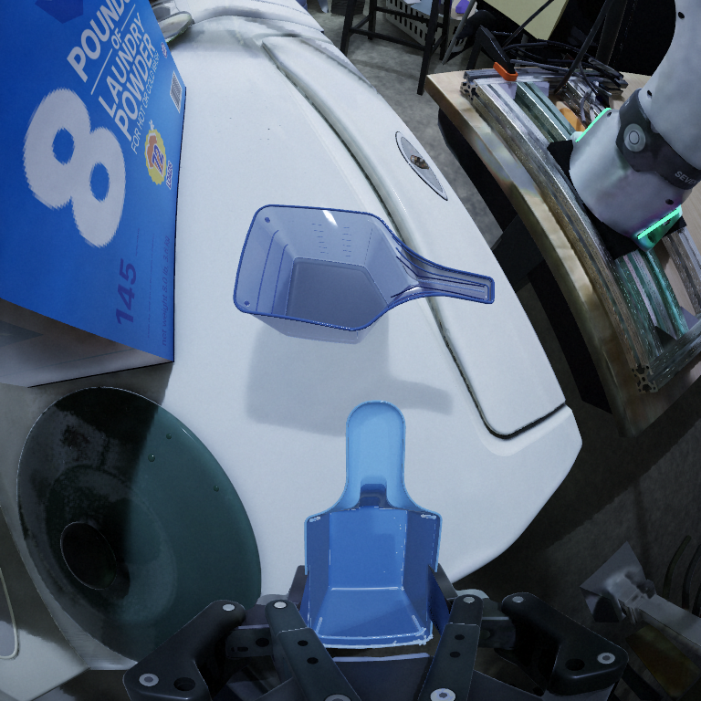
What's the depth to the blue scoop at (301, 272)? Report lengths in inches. about 9.2 inches
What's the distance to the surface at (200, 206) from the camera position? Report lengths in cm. about 24.3 centimeters
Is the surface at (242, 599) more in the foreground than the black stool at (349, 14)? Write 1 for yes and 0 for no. 1
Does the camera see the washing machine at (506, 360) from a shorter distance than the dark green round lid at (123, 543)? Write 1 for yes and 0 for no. 0
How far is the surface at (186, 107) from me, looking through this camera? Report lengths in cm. about 26.2 centimeters
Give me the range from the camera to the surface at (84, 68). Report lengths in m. about 0.103 meters
